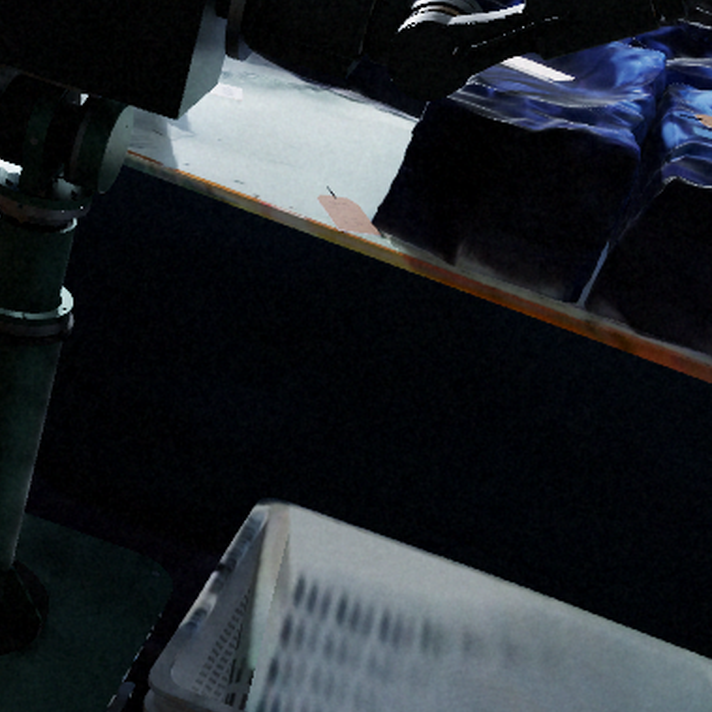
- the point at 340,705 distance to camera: 246 centimetres
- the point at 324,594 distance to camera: 241 centimetres
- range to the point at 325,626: 243 centimetres
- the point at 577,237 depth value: 217 centimetres
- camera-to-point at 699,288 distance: 214 centimetres
